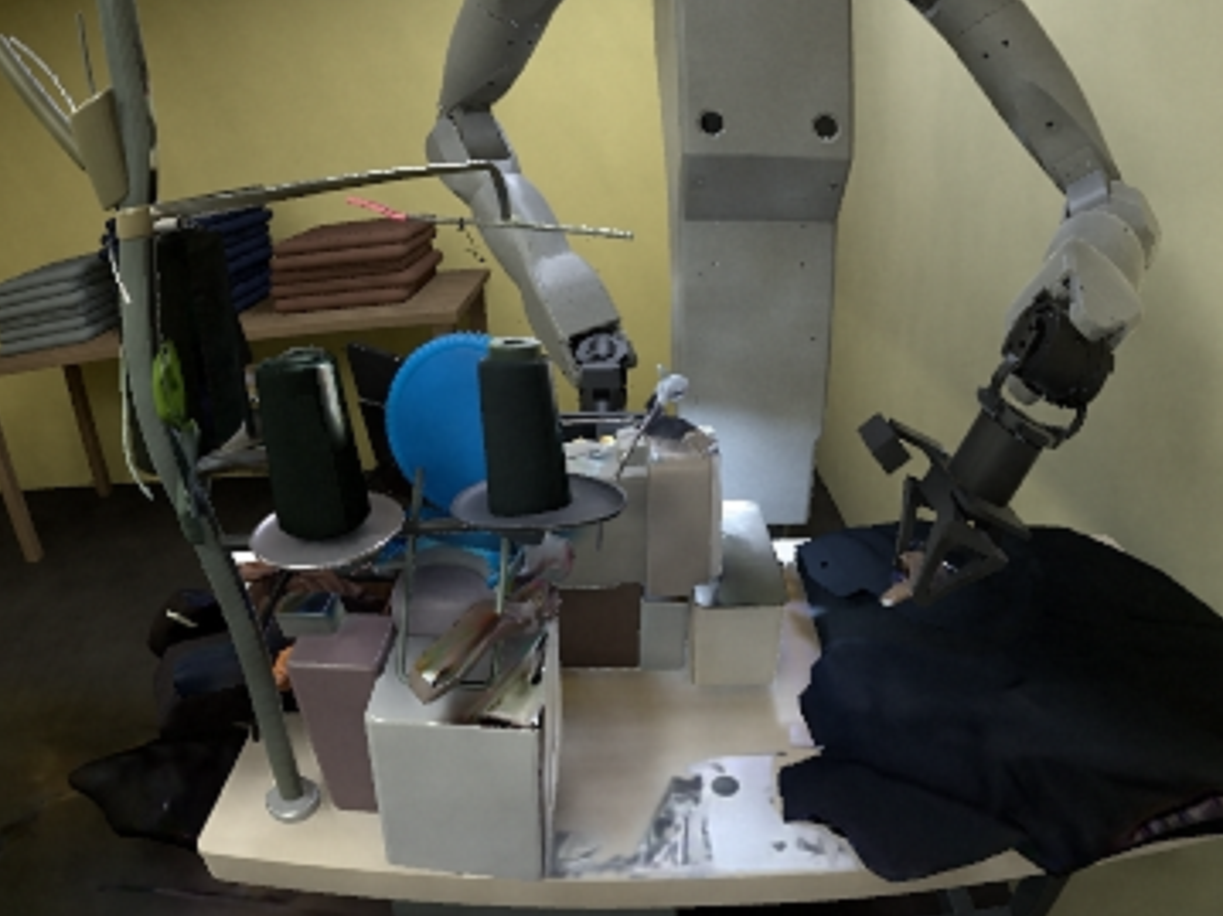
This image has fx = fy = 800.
the black thread cone at (294, 447) depth value: 44.0 cm.
the thread stand at (117, 165) camera range: 36.5 cm.
length (the black thread cone at (294, 447)): 11.2 cm.
